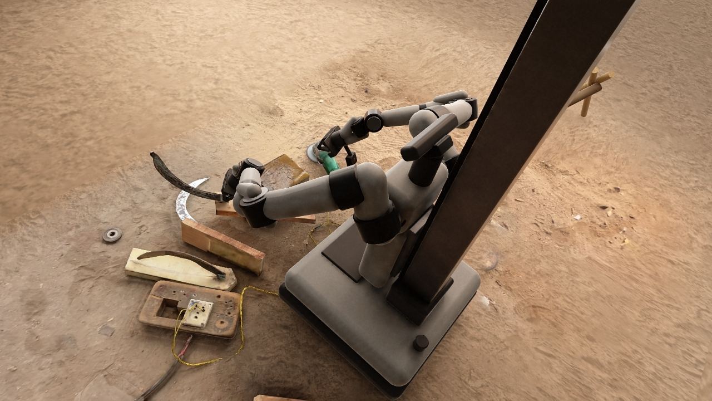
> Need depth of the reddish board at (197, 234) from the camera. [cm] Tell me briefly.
About 146.5 centimeters from the camera.
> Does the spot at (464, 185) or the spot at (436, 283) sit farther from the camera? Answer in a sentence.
My answer is the spot at (436, 283).
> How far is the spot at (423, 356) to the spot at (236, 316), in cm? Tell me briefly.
~57.7 centimeters
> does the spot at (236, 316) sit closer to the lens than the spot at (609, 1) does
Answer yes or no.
No
